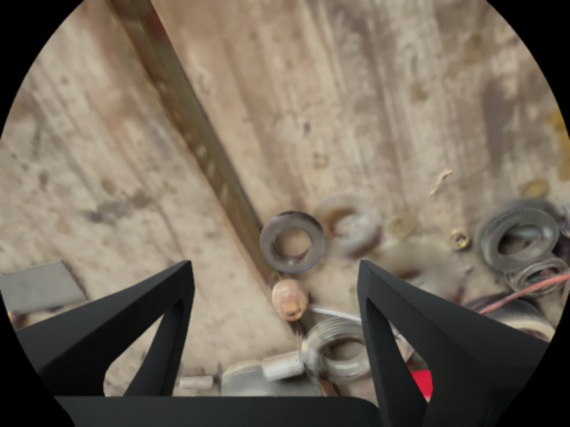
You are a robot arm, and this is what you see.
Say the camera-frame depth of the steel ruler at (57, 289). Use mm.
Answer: about 177 mm
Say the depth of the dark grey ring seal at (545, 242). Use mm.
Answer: about 159 mm
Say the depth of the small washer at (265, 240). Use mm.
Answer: about 159 mm
